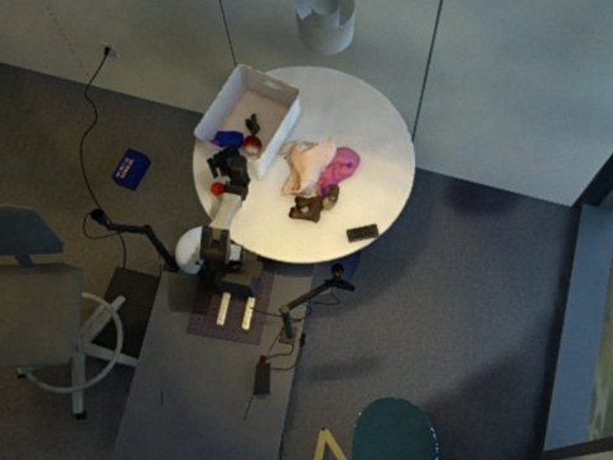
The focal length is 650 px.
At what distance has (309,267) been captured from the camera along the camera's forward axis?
281.4 centimetres

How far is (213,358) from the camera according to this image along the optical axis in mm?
2677

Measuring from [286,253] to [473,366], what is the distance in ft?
4.841

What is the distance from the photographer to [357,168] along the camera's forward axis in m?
2.751

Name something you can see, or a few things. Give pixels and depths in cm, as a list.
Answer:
- white basket [264,102]: 288.6 cm
- dark brown figurine [326,202]: 262.3 cm
- pale pink cloth [312,161]: 265.0 cm

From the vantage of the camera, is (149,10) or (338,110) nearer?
(338,110)

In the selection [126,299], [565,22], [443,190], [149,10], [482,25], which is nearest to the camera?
[565,22]

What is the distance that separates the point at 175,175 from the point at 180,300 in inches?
55.14

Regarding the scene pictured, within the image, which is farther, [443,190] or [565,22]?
[443,190]

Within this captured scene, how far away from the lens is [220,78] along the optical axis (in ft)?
12.289

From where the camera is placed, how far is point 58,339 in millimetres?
2837

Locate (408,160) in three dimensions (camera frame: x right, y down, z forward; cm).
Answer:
(43.0, -29.3, 275.6)

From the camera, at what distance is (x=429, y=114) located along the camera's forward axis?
11.245 feet

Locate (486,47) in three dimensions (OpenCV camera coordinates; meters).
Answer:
(0.787, -0.800, 2.847)

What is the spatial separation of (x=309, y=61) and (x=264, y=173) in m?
0.869

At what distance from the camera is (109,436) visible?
3.440 m

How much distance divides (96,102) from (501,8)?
261.3 centimetres

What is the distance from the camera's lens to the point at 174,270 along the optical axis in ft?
9.238
